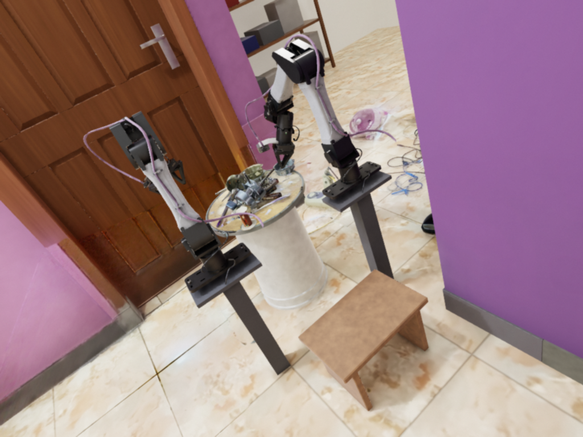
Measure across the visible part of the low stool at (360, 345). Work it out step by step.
Actual size ~ 37.5 cm
Opposite edges: (331, 376), (414, 290)
Size in pixels = sqrt((414 - 331)**2 + (376 - 290)**2) = 120 px
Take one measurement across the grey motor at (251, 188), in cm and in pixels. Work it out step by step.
Actual size ~ 9.1 cm
Opposite edges: (241, 183), (264, 195)
Size in pixels = sqrt((264 - 241)**2 + (195 - 183)**2) = 26 px
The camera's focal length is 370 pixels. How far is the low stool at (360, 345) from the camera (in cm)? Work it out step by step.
Distance = focal length * actual size / size in pixels = 370 * 37.5 / 120 = 115.6 cm
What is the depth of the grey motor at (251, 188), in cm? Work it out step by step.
Distance = focal length * actual size / size in pixels = 370 * 9.1 / 26 = 129.5 cm
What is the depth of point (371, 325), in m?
1.064
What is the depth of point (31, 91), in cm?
139.9
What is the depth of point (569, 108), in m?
0.619
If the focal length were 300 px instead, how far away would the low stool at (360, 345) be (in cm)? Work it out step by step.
Distance = focal length * actual size / size in pixels = 300 * 37.5 / 120 = 93.8 cm
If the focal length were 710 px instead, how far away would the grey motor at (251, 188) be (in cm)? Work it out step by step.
Distance = focal length * actual size / size in pixels = 710 * 9.1 / 26 = 248.5 cm
